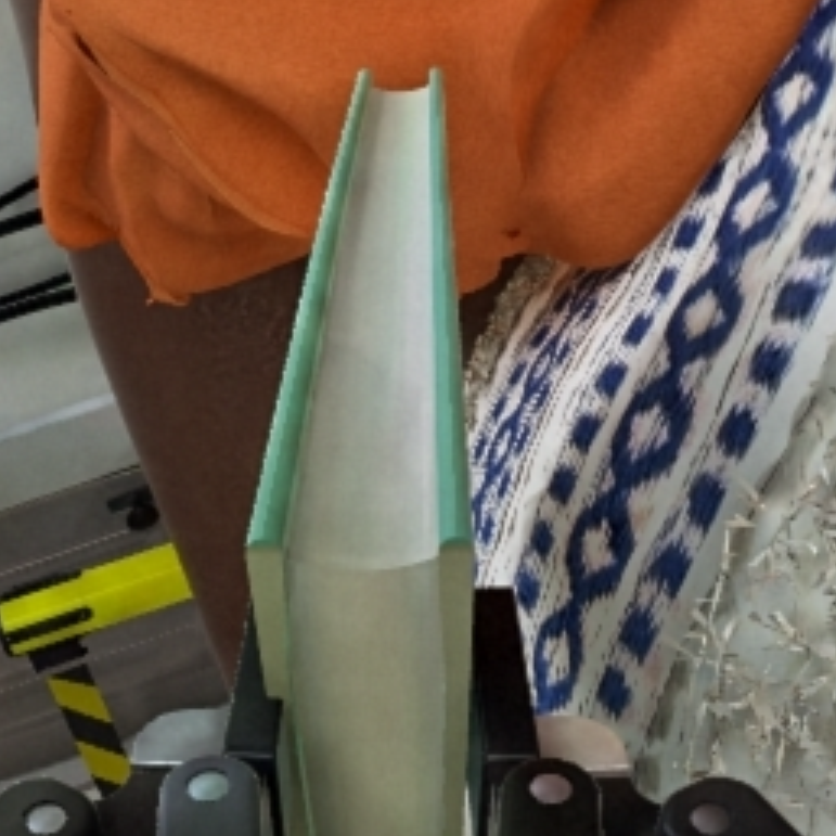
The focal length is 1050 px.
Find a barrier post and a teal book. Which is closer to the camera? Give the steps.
Barrier post: at (89, 596), depth ≈ 105.5 cm
Teal book: at (362, 587), depth ≈ 12.6 cm
Depths: 12.6 < 105.5
Closer: teal book
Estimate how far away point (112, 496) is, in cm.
159.2
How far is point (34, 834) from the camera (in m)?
0.110
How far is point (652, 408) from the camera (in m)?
0.334
